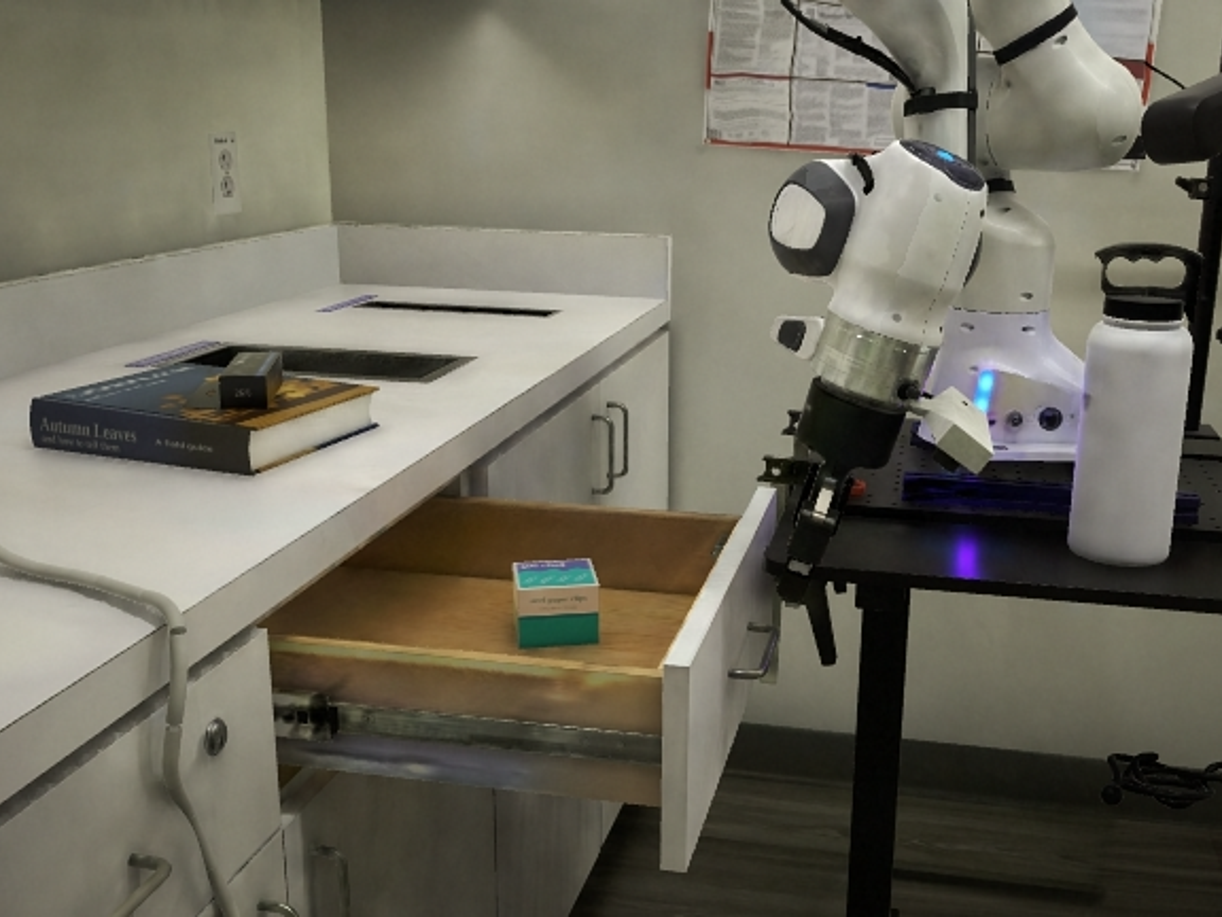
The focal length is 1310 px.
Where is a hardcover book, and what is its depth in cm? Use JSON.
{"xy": [247, 444], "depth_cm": 110.7}
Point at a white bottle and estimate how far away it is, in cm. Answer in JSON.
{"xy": [1138, 521], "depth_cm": 115.1}
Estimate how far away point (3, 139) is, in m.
1.484
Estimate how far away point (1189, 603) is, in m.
1.102
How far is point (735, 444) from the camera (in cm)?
225.0
